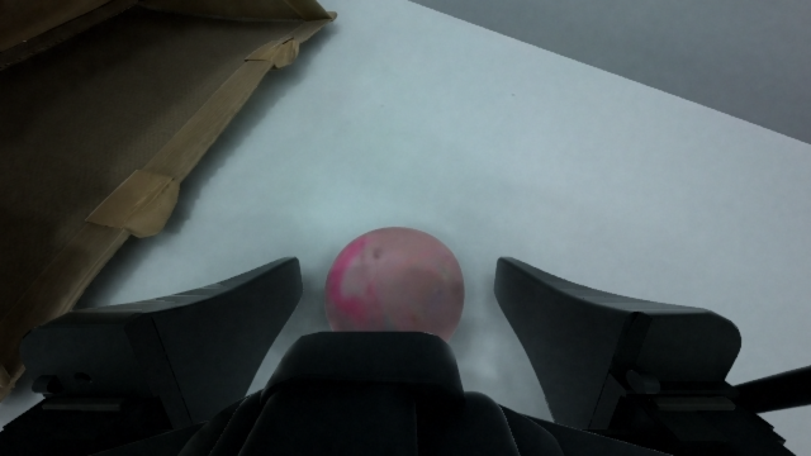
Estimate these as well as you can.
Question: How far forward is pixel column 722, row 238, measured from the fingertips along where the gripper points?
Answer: 52 mm

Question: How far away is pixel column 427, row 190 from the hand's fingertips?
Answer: 76 mm

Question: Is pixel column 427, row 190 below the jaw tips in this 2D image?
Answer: No

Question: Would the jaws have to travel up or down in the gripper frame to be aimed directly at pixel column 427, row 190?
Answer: Up

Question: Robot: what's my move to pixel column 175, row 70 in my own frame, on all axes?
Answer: Left: 191 mm; up: 126 mm; forward: 122 mm

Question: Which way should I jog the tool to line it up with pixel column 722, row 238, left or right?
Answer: Right

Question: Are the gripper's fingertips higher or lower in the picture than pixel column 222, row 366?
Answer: Higher

